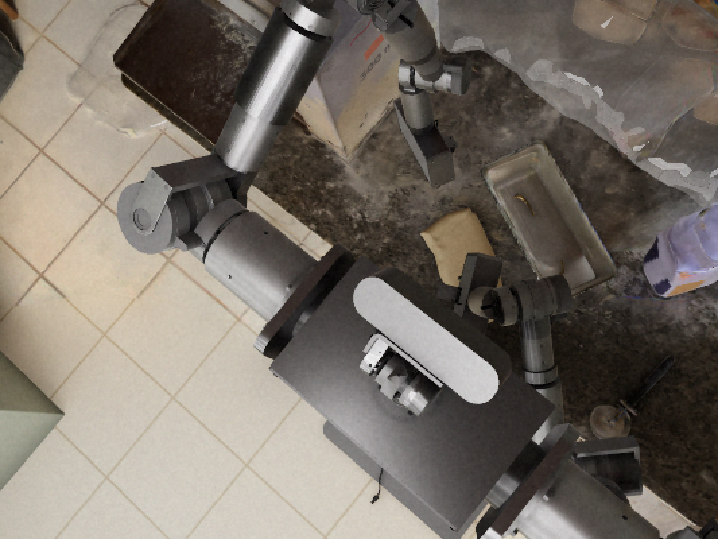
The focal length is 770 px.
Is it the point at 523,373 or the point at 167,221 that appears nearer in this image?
the point at 167,221

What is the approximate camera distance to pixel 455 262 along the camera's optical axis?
147.8 centimetres

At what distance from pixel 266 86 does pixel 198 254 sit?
0.230 meters

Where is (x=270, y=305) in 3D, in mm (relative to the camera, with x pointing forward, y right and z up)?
(946, -110, -44)

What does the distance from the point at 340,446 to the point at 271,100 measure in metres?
1.416

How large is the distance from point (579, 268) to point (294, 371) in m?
0.788

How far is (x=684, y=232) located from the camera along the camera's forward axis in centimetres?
133.1

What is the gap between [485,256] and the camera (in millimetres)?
1257

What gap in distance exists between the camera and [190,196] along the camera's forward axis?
0.971 meters

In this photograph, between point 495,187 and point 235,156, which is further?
point 495,187

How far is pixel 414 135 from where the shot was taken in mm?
1309

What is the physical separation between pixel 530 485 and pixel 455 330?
0.801 feet

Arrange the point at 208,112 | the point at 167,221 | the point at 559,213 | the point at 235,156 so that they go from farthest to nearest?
the point at 559,213, the point at 208,112, the point at 235,156, the point at 167,221

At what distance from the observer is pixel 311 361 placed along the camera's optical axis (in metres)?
0.865

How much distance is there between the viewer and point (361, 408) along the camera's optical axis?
84.7cm

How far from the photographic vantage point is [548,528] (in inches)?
33.30

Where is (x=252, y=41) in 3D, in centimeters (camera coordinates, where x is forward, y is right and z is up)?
(139.1, -19.3, 41.5)

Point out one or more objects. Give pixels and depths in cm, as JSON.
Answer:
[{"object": "grey metal loaf pan", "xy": [539, 185], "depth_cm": 151.5}, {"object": "black handled pizza cutter", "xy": [620, 419], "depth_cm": 140.2}, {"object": "lilac white bag", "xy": [699, 252], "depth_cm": 130.9}]
